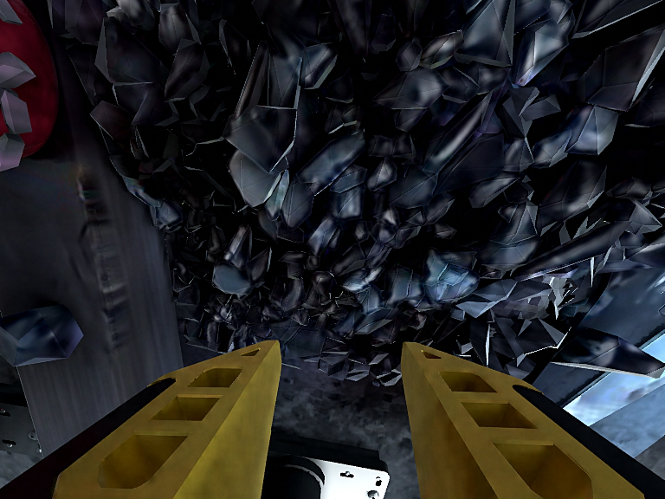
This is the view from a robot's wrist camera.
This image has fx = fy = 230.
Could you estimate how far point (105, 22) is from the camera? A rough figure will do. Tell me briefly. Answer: Close to 0.11 m.
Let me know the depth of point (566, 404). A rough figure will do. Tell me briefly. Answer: Approximately 0.22 m.
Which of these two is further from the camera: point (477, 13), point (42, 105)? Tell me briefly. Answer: Point (42, 105) lies farther out.
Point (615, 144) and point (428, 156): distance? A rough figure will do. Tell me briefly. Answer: About 0.10 m, straight-line.
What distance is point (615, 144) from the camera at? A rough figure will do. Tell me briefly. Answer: That's 0.12 m.
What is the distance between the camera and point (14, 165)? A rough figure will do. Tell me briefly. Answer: It's about 0.12 m away.
